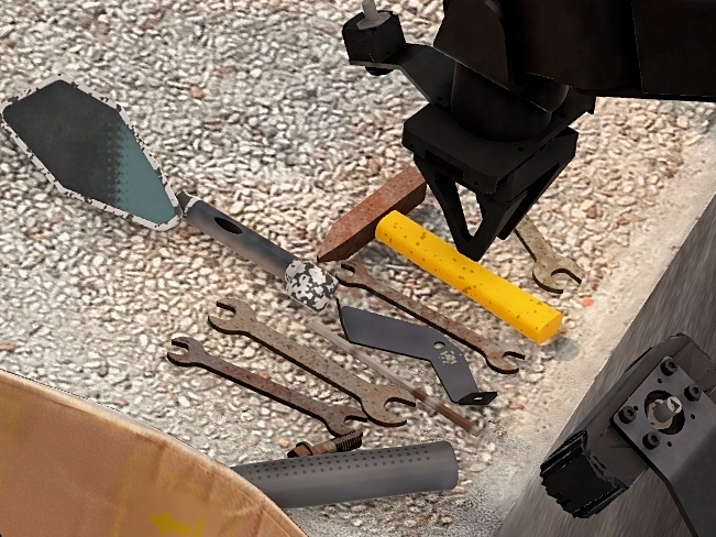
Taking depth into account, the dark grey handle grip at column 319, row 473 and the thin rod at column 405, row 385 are 0.1 meters apart.
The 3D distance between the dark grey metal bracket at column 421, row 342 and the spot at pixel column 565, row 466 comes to 0.7 meters.
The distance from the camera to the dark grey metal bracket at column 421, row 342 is 2.8 meters.
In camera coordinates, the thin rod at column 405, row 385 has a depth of 2.8 meters.
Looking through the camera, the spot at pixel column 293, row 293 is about 2.8 meters away.
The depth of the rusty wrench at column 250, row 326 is 2.8 meters.
